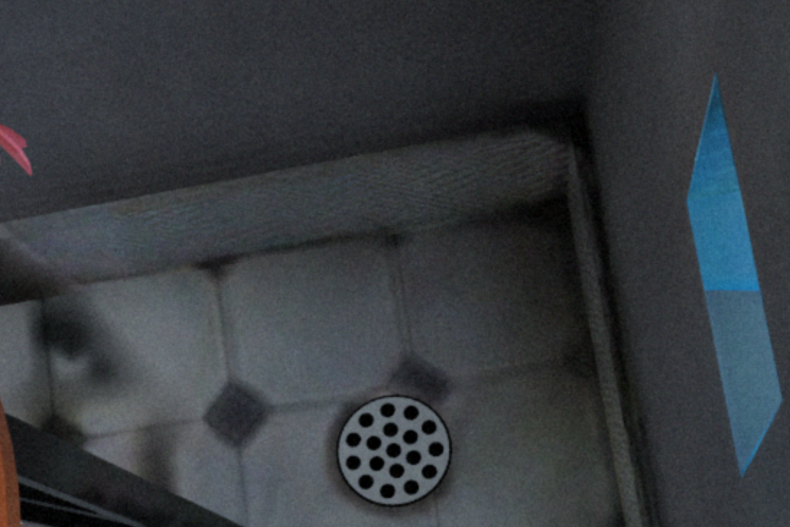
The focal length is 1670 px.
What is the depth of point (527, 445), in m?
1.19
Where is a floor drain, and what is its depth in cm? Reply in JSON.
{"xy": [418, 456], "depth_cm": 120.4}
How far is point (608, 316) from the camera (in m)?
1.08
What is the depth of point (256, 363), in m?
1.24
